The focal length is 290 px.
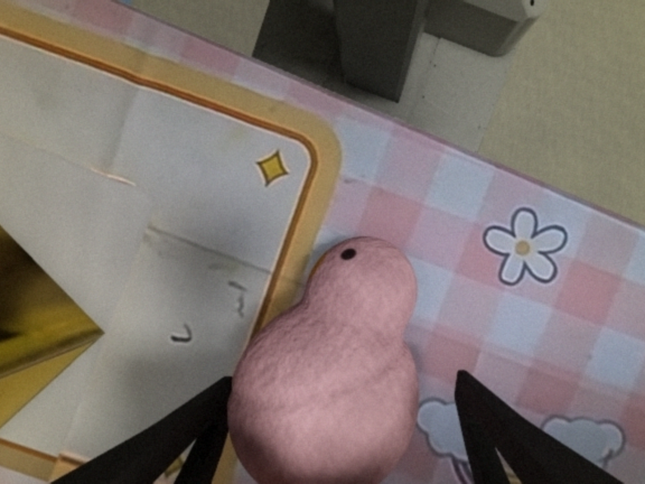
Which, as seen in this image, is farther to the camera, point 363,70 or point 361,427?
point 363,70

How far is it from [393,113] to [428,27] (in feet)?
0.567

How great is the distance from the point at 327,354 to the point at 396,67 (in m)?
0.501

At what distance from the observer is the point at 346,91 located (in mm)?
591

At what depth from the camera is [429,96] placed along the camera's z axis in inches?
22.11

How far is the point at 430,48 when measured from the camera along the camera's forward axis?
55.9 cm

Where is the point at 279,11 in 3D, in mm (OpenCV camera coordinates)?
(-75, -459, 602)

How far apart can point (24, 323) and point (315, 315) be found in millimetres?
122

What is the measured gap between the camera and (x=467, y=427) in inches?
3.69

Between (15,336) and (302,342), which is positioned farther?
(15,336)

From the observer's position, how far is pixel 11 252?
0.157m

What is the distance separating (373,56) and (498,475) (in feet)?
1.723

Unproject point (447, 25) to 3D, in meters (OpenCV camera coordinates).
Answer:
(0.241, -0.407, 0.515)

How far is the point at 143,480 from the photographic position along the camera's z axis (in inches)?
3.03

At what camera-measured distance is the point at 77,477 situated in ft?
0.233

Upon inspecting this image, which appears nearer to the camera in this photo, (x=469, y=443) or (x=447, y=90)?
(x=469, y=443)

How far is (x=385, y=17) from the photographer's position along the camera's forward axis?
362 millimetres

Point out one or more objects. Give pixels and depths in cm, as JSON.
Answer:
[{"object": "small pink plush toy", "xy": [334, 427], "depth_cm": 8.1}]
